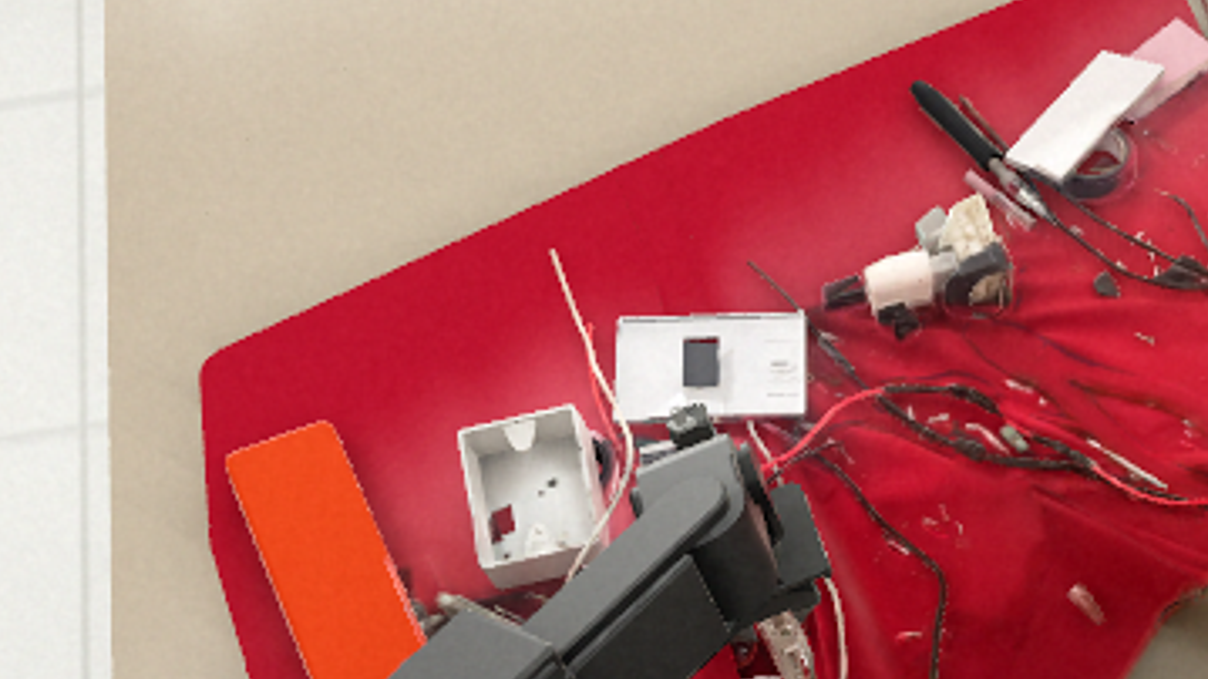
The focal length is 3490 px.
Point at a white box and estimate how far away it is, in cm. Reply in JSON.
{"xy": [546, 452], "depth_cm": 226.5}
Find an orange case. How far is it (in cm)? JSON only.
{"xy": [324, 502], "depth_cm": 225.3}
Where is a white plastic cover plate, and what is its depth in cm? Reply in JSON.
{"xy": [752, 337], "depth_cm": 233.2}
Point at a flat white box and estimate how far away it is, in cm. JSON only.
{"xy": [1078, 119], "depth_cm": 243.2}
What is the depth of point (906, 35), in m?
2.530
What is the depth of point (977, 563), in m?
2.234
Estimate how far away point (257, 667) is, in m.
2.208
